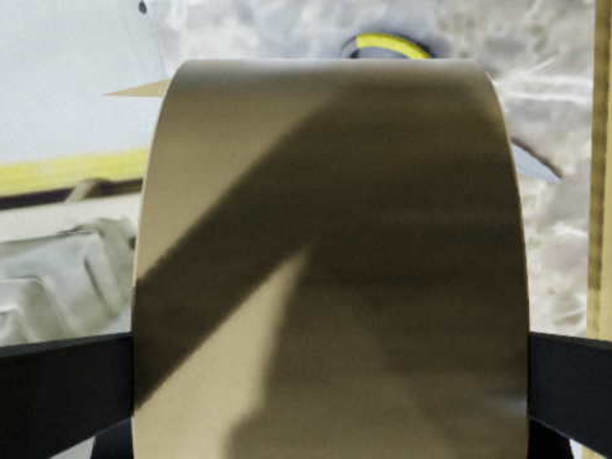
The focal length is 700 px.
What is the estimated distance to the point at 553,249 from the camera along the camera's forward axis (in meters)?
0.611

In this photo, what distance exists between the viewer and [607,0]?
157mm

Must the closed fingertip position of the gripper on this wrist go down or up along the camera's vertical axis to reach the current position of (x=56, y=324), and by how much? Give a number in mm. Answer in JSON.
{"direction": "down", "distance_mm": 150}

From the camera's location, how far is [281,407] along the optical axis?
8.3 centimetres

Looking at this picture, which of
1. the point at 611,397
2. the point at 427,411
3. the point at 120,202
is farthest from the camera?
the point at 120,202

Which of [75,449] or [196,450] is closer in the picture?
[196,450]

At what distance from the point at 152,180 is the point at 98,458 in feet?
0.114

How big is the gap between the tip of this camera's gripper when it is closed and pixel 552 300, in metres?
0.585

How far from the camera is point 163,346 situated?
8.4 cm

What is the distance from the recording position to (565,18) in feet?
1.665

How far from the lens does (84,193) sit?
1490mm

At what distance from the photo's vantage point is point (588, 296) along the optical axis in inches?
7.97

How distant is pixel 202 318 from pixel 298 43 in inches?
19.19

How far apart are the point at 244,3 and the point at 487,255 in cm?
48.9

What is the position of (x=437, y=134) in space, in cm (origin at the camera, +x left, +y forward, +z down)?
(-1.7, 9.2, -1.3)

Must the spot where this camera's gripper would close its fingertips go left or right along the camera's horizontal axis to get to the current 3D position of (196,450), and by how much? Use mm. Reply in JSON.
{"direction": "left", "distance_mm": 17}

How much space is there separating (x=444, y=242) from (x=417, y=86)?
1.07 inches

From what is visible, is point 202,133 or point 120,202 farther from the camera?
point 120,202

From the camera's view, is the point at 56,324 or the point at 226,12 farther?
the point at 56,324

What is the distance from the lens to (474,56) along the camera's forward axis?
532 millimetres

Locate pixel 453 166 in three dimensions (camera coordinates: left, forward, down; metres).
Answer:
(-0.019, 0.089, -0.008)

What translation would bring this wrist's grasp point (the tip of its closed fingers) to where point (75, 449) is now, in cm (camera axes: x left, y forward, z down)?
(40.5, 114.8, 36.3)

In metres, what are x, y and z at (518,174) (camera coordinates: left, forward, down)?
(-0.177, 0.578, -0.046)

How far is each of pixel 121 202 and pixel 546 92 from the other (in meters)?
1.046

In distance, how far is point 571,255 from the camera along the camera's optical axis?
2.008ft

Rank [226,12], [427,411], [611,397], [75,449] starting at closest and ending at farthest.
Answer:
[611,397] < [427,411] < [226,12] < [75,449]
